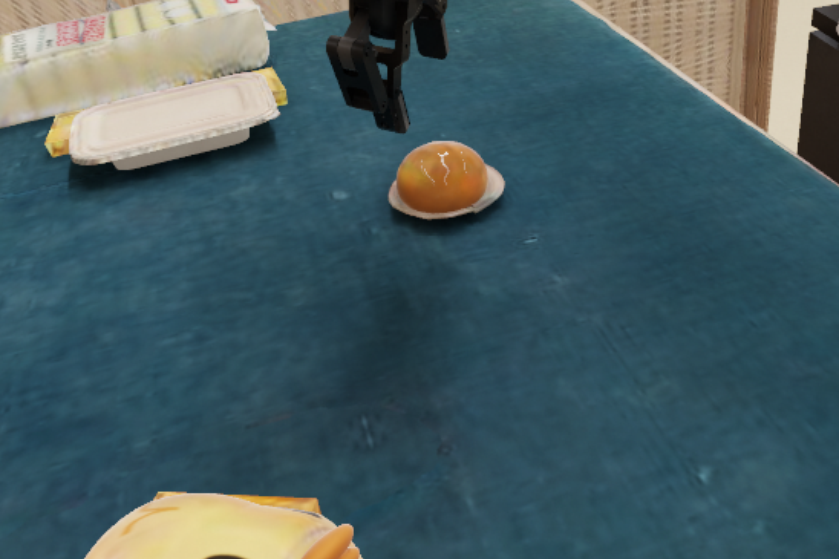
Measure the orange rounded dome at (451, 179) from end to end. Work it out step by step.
True span ≈ 8.5 cm
Edges: (396, 179), (503, 179)
Span in the image = 503 - 396 = 107 px
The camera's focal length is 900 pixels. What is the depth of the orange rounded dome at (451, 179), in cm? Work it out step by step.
Depth = focal length × true span / span in the image = 900 × 8.5 / 107 = 71.5 cm
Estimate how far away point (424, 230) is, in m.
0.680
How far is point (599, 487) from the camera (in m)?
0.453
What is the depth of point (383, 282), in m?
0.629
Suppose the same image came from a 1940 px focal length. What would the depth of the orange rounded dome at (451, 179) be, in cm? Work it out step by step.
Depth = focal length × true span / span in the image = 1940 × 8.5 / 107 = 154.1 cm
